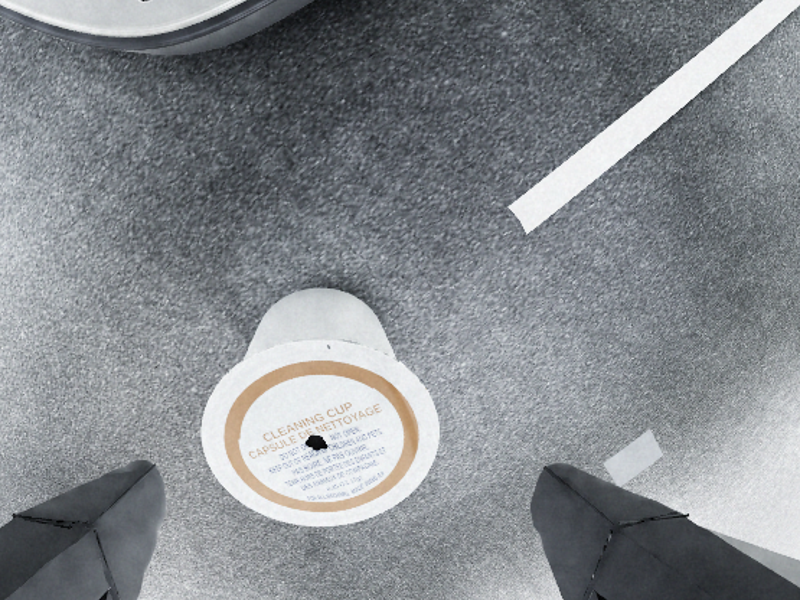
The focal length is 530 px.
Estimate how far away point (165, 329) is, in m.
0.15
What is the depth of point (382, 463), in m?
0.11
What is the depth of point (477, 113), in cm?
12.5
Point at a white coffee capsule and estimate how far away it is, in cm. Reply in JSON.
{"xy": [313, 367], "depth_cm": 10.3}
